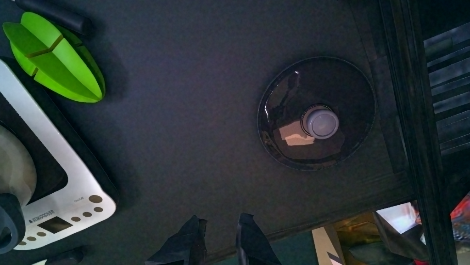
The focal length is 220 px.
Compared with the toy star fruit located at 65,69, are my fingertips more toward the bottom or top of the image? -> Bottom
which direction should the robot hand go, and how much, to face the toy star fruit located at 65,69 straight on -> Left: 13.3 cm; up: 6.4 cm
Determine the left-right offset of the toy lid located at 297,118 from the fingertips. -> Right: 6.4 cm
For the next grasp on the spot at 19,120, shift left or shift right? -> Left
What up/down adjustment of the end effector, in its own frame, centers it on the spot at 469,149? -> Down: 2.1 cm
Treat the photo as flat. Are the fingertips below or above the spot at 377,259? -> Above
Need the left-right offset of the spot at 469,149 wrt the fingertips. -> Right: 25.9 cm
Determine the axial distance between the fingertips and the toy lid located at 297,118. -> 11.6 cm
